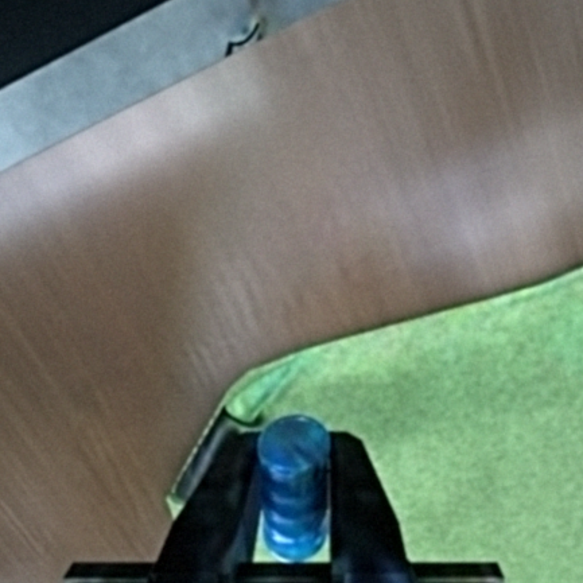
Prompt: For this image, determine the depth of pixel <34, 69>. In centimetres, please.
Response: 31.8

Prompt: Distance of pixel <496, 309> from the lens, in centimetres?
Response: 13.5

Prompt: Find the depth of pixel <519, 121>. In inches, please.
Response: 4.4

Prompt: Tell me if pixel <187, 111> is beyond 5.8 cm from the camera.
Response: yes

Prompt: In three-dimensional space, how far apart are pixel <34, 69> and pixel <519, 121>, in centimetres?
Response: 40.6

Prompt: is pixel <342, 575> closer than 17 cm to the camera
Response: yes

